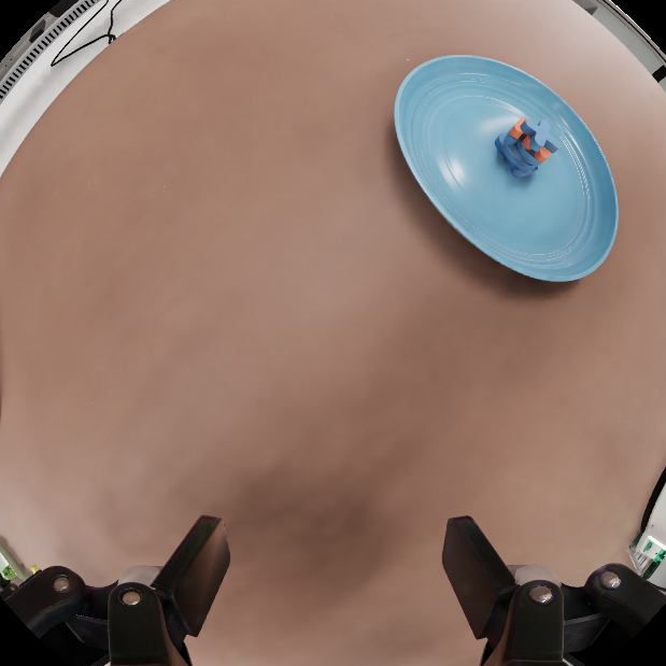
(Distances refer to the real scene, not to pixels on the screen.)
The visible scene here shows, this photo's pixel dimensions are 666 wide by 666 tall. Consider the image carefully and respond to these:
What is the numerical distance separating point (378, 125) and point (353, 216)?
80 mm

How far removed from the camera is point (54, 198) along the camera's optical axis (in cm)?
18.4

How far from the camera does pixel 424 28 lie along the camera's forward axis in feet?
0.572

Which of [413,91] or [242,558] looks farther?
[242,558]

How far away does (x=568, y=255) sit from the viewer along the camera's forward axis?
16.5cm

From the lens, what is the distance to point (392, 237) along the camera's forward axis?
177 millimetres

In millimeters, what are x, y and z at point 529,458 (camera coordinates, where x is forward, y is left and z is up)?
(176, -149, -96)

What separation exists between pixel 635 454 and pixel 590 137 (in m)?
0.313

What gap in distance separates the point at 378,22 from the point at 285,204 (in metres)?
0.241

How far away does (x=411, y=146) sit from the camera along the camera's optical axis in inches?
6.47

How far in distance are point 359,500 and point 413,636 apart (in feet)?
0.672

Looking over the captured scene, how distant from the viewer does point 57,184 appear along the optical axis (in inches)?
7.23

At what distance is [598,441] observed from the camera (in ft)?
0.570

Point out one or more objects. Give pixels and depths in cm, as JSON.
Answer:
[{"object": "blue plate", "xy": [440, 113], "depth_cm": 17.0}]

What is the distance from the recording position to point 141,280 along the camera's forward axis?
7.13 inches

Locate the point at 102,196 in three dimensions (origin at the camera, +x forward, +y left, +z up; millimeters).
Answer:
(182, 200, 117)
